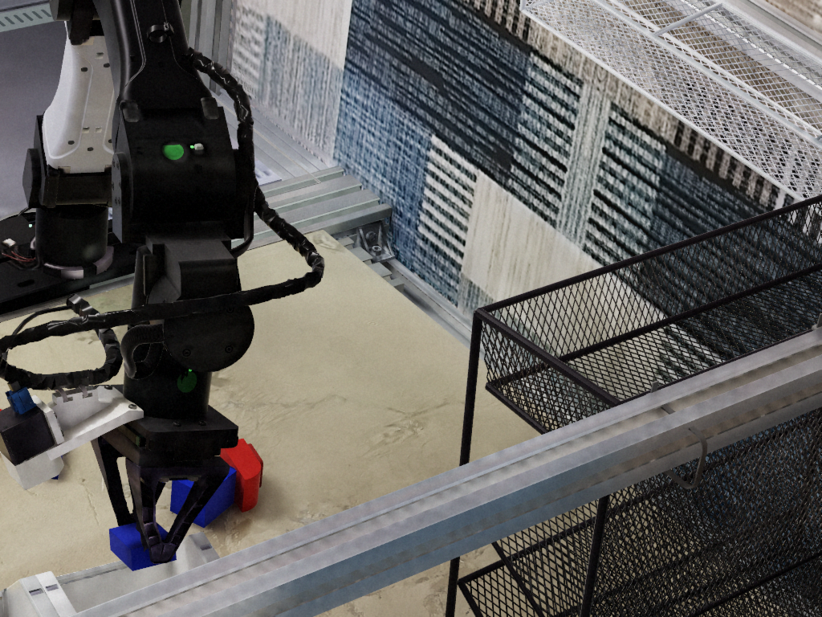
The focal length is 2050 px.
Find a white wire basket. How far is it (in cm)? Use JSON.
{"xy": [766, 110], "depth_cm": 138.3}
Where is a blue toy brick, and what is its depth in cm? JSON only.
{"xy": [135, 554], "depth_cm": 135.6}
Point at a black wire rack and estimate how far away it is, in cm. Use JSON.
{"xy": [590, 590], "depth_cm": 113.5}
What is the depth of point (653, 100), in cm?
147.5
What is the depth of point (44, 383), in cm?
131.3
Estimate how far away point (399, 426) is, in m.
1.674
